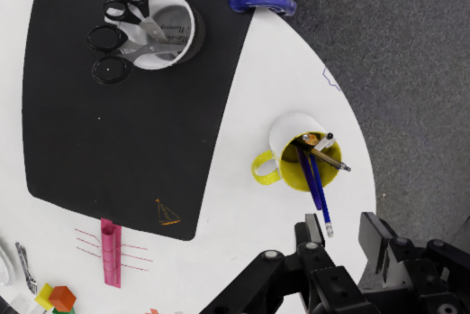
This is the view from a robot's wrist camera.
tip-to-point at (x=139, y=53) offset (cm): 18.9 left, 13.2 up, 12.7 forward
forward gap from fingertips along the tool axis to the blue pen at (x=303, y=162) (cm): 20.8
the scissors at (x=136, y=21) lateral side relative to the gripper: left
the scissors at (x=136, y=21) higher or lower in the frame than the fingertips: higher
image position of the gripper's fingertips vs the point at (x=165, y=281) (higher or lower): higher
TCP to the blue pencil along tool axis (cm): 14.2
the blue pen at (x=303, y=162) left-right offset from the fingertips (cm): 0.2 left
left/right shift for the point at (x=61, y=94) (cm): 38.5 left
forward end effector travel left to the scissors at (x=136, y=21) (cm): 11.8
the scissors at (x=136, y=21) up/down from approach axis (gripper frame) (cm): 16.8 up
